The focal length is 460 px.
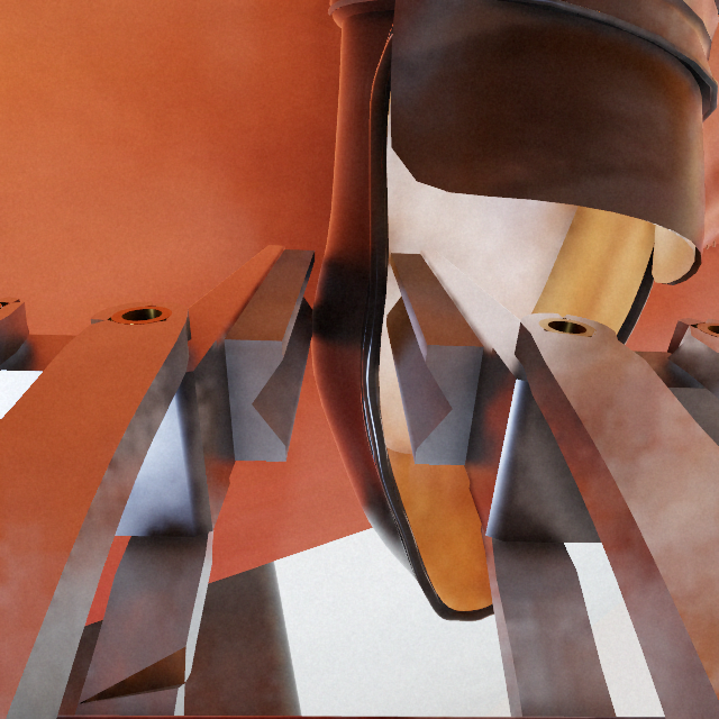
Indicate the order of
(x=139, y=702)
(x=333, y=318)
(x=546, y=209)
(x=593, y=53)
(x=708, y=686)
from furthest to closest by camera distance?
(x=546, y=209) → (x=333, y=318) → (x=593, y=53) → (x=139, y=702) → (x=708, y=686)

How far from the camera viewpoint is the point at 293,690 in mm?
298

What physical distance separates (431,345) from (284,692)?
1.043ft

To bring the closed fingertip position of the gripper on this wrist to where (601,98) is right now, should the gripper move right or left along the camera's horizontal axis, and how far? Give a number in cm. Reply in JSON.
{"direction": "right", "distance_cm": 3.5}

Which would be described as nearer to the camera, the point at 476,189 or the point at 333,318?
the point at 476,189

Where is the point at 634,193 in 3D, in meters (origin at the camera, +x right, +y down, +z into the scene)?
(0.039, -0.023, 0.065)

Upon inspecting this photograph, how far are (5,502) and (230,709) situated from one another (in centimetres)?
33.0

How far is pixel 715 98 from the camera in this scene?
0.075m

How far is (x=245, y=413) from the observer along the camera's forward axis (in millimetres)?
65

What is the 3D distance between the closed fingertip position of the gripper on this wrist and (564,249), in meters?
0.071

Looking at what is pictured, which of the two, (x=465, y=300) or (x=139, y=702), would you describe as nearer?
(x=139, y=702)

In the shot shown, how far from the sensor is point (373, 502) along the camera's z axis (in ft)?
0.392

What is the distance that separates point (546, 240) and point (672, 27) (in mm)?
76

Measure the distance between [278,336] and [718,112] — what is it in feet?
0.785

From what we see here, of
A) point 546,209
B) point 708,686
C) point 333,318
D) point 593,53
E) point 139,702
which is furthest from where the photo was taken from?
point 546,209

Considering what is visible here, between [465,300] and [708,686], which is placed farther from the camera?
[465,300]

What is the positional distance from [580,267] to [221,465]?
11.7 cm

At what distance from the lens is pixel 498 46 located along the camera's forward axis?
65mm

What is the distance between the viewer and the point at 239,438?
0.066m

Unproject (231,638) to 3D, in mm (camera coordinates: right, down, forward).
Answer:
(-86, 189, 312)

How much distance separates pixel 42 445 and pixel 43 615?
0.043ft

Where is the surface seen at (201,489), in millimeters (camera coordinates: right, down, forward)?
(-19, 15, 54)

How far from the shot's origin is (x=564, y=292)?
0.456ft

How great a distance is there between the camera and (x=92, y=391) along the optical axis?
1.34 inches

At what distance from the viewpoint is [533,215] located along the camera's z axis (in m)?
0.137

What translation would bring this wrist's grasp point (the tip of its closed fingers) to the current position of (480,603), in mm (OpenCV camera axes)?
(33, 81, 1)

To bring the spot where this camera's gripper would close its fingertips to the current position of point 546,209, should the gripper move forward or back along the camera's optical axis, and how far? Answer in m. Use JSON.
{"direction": "forward", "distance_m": 0.019}
